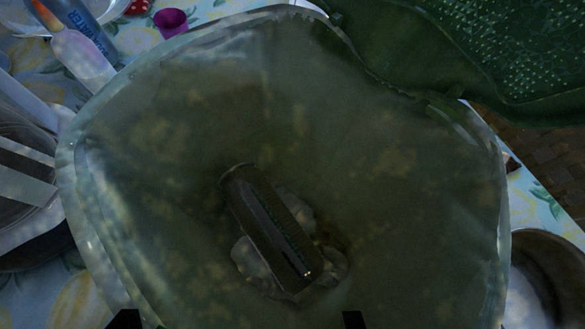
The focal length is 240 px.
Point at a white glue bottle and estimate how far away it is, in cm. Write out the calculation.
Position in the image: (78, 47)
Opposite edges: (66, 67), (92, 41)
Size in the image = √((92 - 66)² + (67 - 41)²) = 37 px
Physical size ≈ 5.0 cm
Depth = focal length × physical size / size in the image = 240 × 5.0 / 37 = 32.4 cm
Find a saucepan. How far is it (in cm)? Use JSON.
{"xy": [548, 300], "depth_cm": 33.6}
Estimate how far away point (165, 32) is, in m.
0.404
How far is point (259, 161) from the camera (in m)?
0.316
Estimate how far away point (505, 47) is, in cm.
12.8
